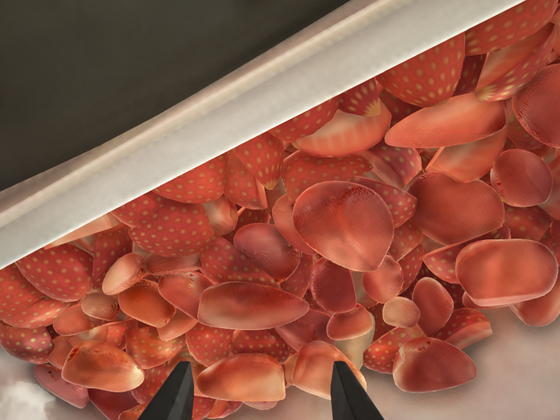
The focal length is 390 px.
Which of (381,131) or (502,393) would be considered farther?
(502,393)

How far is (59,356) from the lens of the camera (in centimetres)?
16.4

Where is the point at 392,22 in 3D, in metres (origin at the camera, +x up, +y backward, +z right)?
(0.027, -0.059, 0.016)

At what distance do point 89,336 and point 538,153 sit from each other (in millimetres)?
190

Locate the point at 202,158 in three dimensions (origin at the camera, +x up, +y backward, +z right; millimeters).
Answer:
(9, -70, -14)

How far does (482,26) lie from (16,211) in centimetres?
11.5

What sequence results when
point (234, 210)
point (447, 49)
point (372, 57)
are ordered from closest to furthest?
1. point (372, 57)
2. point (447, 49)
3. point (234, 210)

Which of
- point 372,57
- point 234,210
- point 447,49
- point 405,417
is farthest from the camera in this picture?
point 405,417

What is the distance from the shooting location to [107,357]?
0.148m

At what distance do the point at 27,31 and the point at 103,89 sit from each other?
3.4 centimetres

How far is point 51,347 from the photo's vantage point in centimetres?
16.4

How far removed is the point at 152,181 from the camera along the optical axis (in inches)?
2.81

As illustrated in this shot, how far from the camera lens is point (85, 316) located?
0.514 feet

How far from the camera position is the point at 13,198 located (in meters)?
0.138

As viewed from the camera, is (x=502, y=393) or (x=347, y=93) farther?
(x=502, y=393)

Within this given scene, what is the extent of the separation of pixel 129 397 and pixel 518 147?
194mm

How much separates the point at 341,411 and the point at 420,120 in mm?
83

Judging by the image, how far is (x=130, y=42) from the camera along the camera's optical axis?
15.7 centimetres

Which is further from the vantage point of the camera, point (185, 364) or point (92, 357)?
point (92, 357)

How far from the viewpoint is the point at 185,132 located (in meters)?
0.067

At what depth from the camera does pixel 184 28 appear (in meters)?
0.155

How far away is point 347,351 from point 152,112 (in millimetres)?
133

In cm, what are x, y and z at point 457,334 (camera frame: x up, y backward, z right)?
(-5.0, -16.1, 7.2)
